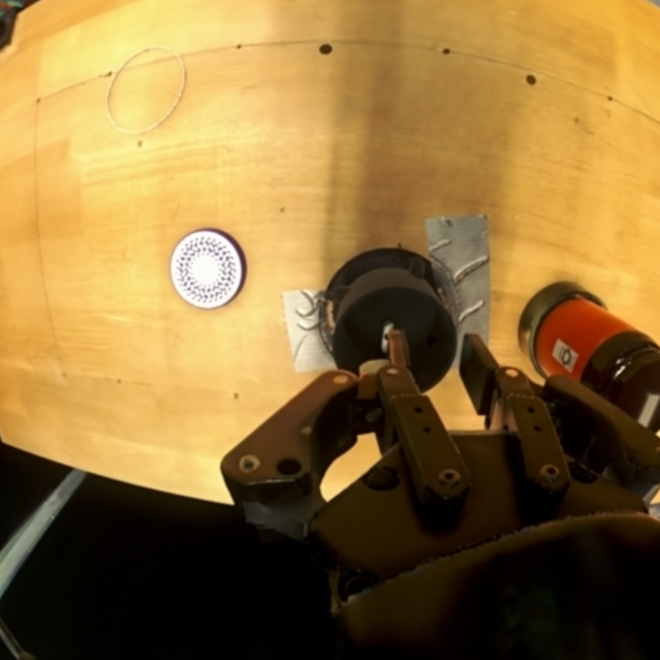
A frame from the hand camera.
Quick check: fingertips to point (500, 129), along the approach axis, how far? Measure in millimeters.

126 millimeters

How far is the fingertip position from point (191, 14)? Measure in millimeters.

329 millimeters

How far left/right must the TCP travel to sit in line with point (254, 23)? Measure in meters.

0.120 meters to the left

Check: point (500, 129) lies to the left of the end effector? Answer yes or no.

No

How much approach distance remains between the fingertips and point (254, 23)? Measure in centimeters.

13.1 centimeters

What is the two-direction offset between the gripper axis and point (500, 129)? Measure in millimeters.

69 millimeters to the right, then 127 millimeters up

